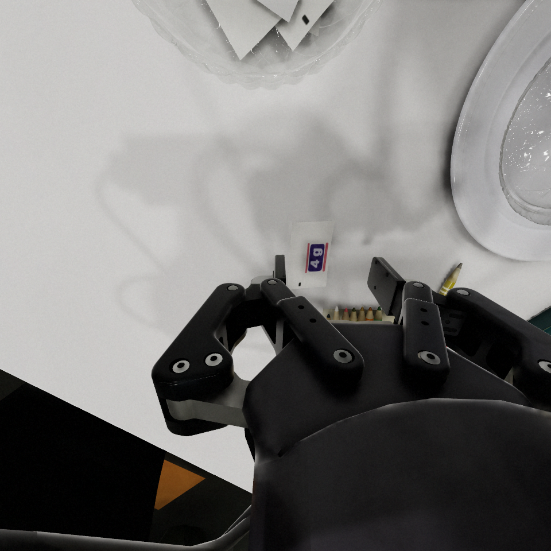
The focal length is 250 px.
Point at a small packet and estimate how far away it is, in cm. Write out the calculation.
Position in the image: (303, 271)
Endpoints: (307, 288), (313, 221)
Span in pixels = sqrt((313 - 307)**2 + (288 - 221)**2) = 67 px
Real span ~ 5.9 cm
Depth = focal length * real span / span in pixels = 250 * 5.9 / 67 = 22.0 cm
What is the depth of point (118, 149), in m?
0.17
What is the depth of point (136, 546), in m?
0.07
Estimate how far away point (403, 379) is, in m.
0.07
